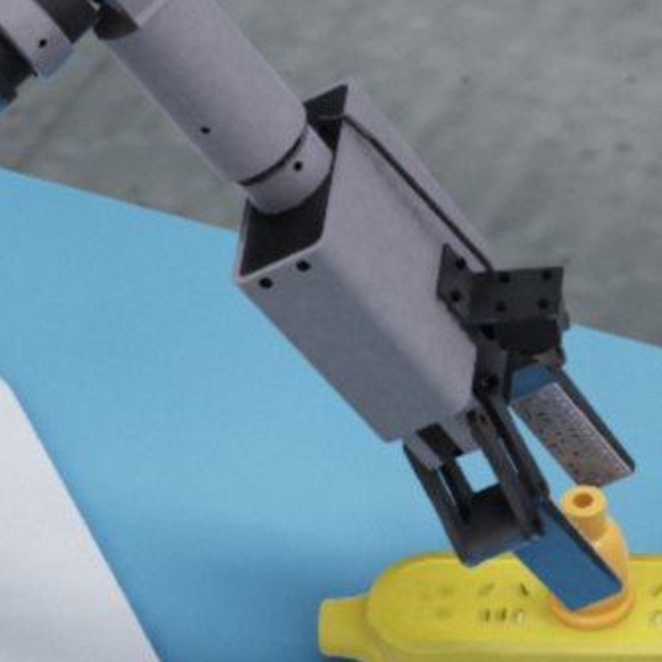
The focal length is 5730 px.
Input: The spot at pixel 234,44 or the spot at pixel 275,356: which one is nearer the camera?
Output: spot at pixel 234,44
Input: The spot at pixel 4,188 or the spot at pixel 500,293: which one is nearer the camera?
Output: spot at pixel 500,293
Input: The spot at pixel 291,218 or the spot at pixel 554,42: which one is nearer the camera?
Output: spot at pixel 291,218
Input: Is the spot at pixel 265,87 more than 1 m from where the picture was taken?
Output: Yep
Input: Kindly provide the distance between the spot at pixel 500,293 and the spot at pixel 265,87. I need it in m. Just the number.
Output: 0.13
